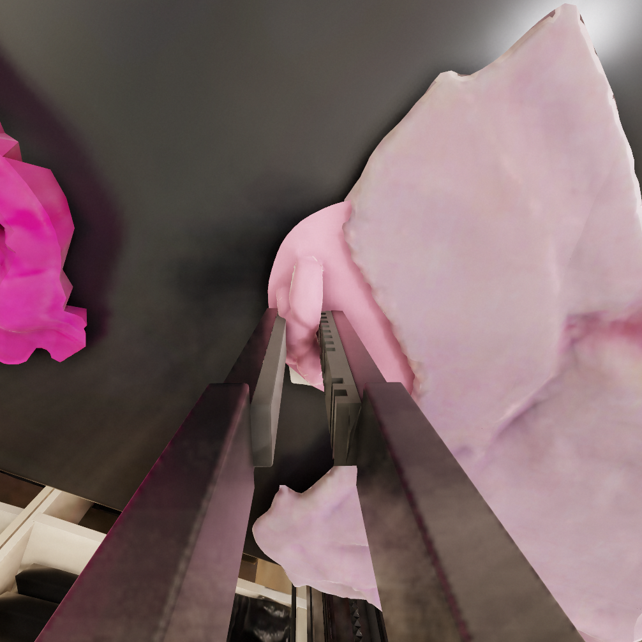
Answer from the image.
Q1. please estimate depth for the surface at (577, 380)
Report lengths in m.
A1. Around 0.089 metres.

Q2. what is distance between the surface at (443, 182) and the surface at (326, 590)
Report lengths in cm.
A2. Around 16.0 centimetres.

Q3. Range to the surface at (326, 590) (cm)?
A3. Around 12.6 centimetres.

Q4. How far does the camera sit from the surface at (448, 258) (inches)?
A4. Around 3.3 inches.

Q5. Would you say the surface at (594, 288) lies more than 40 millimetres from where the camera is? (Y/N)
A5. Y.

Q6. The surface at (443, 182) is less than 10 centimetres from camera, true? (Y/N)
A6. Y.

